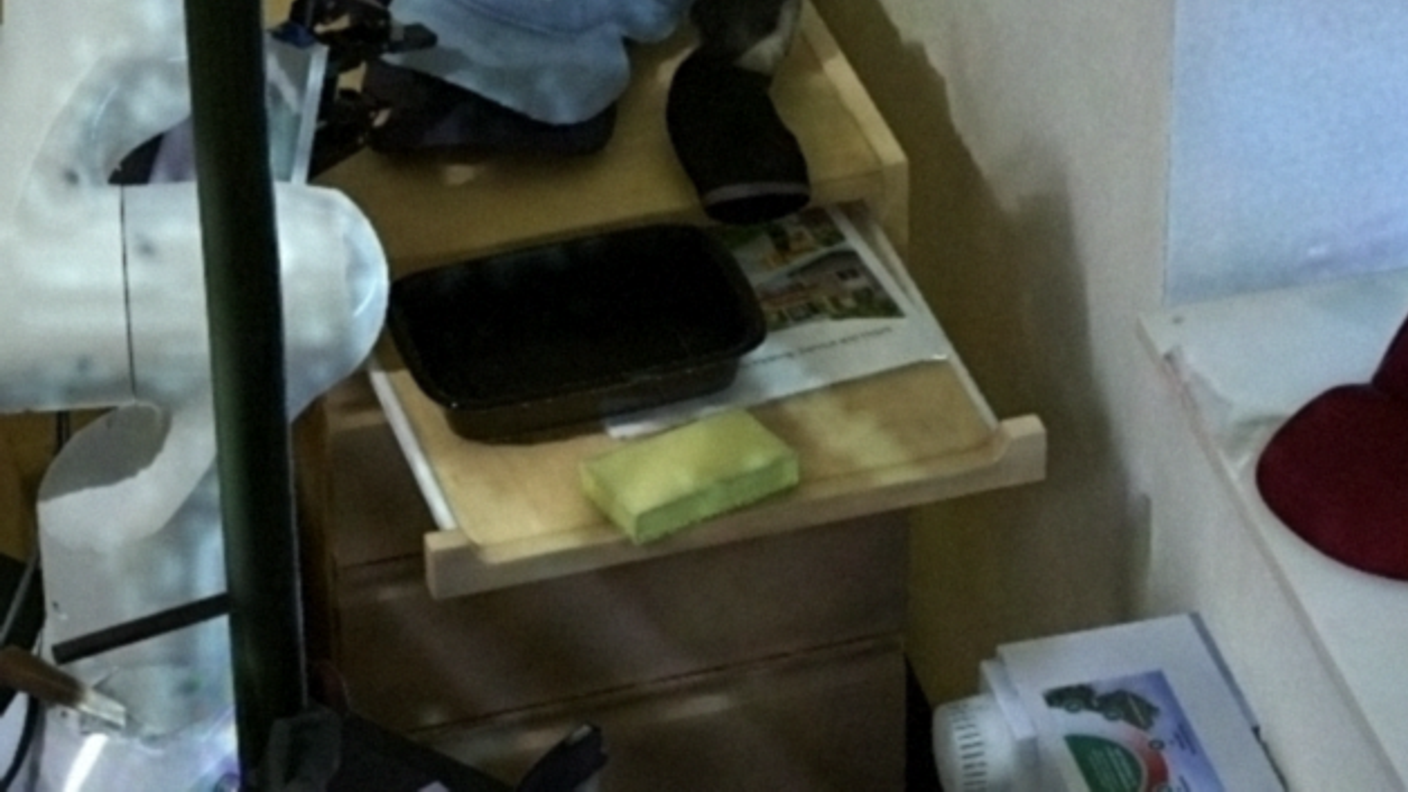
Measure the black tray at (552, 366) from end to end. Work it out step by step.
Actual span: about 22.4 cm
Edge pixels: (406, 365), (757, 294)
Apparent span = sqrt((757 - 406)^2 + (365 - 294)^2) = 358 px
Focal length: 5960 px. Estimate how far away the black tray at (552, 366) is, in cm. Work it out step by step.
Distance from the camera = focal length * actual span / apparent span = 5960 * 22.4 / 358 = 372.9 cm
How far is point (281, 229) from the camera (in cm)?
293.9
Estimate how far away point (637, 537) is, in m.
3.53
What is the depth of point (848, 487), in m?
3.58
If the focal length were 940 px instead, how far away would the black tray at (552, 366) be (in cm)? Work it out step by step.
Distance from the camera = focal length * actual span / apparent span = 940 * 22.4 / 358 = 58.8 cm
